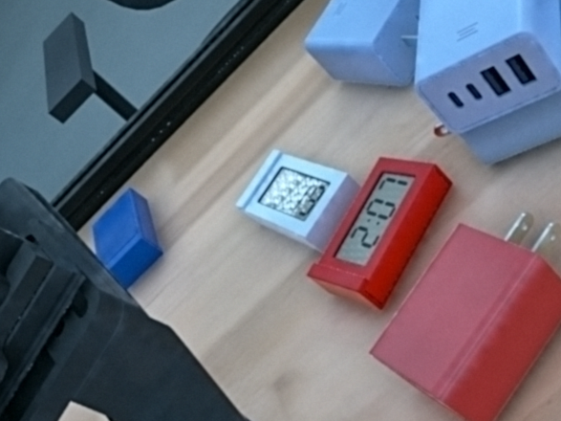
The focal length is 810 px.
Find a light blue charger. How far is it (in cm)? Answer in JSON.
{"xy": [481, 36], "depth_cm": 26.3}
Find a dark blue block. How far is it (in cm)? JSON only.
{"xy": [134, 223], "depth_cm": 44.4}
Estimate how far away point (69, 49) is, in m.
1.21
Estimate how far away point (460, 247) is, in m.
0.26
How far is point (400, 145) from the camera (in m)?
0.36
